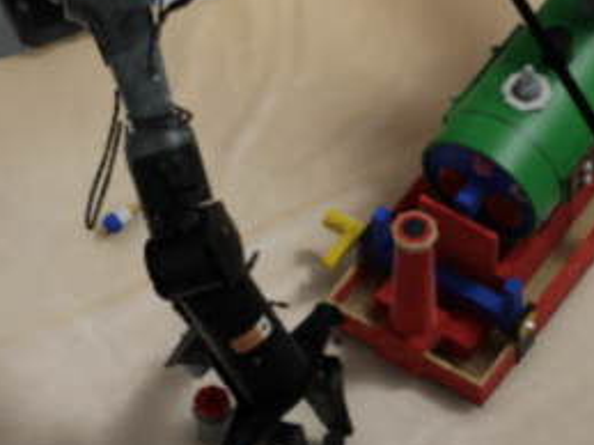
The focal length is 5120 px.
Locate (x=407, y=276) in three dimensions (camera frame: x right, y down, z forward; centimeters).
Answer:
(8.8, 4.3, 408.9)

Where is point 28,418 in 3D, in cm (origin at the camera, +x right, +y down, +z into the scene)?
(-21.9, 16.0, 416.9)

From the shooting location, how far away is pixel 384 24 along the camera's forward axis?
14.430 feet

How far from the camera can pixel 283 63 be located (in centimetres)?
437.6

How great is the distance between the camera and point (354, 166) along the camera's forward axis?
431.2 centimetres

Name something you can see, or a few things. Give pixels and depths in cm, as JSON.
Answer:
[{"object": "chimney", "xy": [416, 317], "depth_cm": 413.3}, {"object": "blue bar", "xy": [485, 299], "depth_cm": 416.9}]

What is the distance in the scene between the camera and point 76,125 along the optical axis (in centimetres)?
434.0

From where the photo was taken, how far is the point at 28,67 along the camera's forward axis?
437.7cm

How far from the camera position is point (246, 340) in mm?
4012

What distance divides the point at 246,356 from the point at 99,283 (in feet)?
0.860

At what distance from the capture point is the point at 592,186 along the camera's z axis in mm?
4255

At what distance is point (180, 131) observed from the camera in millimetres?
3973
